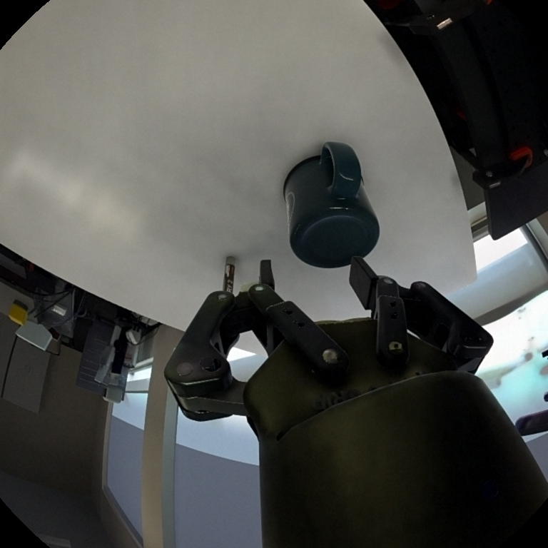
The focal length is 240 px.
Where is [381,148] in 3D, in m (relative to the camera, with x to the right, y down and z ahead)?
(0.125, -0.147, 0.239)

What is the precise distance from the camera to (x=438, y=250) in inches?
15.10

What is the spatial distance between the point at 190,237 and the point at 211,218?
0.055m

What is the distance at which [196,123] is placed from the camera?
0.217 metres

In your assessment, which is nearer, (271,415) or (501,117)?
(271,415)

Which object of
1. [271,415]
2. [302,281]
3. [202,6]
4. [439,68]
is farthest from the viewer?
[439,68]

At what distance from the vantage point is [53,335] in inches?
39.02

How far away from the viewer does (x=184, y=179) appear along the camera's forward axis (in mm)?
278

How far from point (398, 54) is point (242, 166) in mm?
217

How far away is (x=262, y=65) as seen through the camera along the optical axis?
0.169m

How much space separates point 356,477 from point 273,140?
277mm

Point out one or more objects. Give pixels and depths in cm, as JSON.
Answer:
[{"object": "dark blue mug", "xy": [316, 193], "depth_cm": 21.9}]

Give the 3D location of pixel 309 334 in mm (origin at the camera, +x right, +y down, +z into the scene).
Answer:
(13, 22, 86)

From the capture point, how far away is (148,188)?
28.3 cm

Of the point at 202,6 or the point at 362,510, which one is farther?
the point at 202,6

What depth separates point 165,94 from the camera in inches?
7.30

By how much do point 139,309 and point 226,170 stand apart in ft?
1.598

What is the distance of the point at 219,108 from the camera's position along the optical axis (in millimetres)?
206
